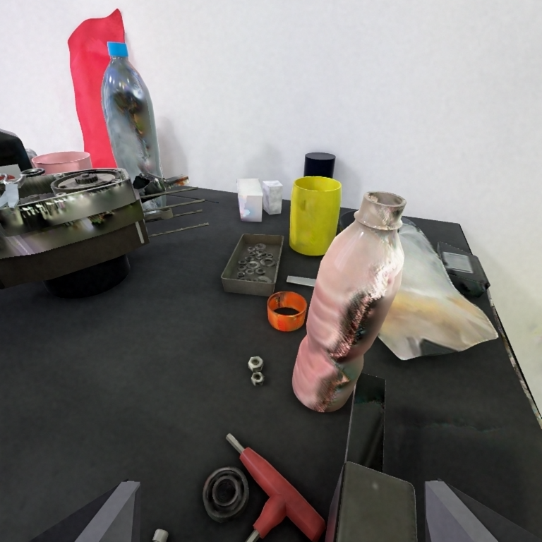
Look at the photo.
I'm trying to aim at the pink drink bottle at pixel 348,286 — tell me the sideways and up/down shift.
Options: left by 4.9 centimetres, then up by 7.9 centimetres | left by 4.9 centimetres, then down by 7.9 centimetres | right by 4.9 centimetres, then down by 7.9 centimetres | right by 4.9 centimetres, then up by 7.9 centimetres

right by 4.9 centimetres, then up by 7.9 centimetres

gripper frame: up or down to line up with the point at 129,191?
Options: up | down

up

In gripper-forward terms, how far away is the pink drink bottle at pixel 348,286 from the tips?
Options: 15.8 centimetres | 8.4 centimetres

8.4 centimetres

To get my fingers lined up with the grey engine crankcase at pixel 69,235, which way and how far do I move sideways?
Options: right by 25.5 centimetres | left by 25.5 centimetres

left by 25.5 centimetres

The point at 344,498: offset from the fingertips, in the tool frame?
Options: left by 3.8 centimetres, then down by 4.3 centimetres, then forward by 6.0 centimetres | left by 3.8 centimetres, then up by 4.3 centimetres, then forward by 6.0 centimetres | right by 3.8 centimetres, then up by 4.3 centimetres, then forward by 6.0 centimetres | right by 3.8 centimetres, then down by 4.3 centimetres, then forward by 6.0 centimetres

right by 3.8 centimetres, then down by 4.3 centimetres, then forward by 6.0 centimetres

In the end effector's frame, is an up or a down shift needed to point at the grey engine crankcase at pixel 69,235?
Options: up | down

up

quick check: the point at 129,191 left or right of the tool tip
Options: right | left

left

